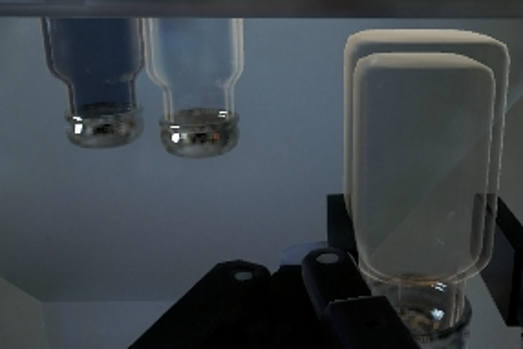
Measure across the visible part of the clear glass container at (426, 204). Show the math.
Physical span ~ 8.3 cm
Opposite edges: (426, 29), (426, 334)
Span in the image = 334 - 29 = 305 px
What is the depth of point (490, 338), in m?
0.809
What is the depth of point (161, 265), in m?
0.462
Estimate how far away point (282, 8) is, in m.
0.208
